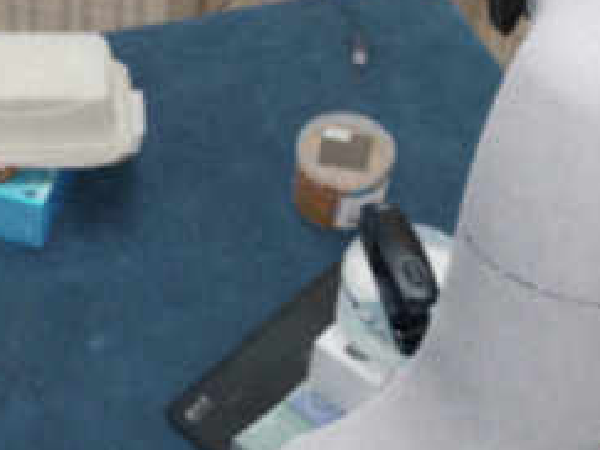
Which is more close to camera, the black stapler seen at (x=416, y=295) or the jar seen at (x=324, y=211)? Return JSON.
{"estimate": "black stapler"}
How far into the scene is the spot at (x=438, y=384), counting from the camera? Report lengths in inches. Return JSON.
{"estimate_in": 29.5}
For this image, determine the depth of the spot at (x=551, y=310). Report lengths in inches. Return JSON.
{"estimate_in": 27.2}
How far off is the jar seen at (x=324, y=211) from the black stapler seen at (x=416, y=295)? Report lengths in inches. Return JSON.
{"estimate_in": 12.0}
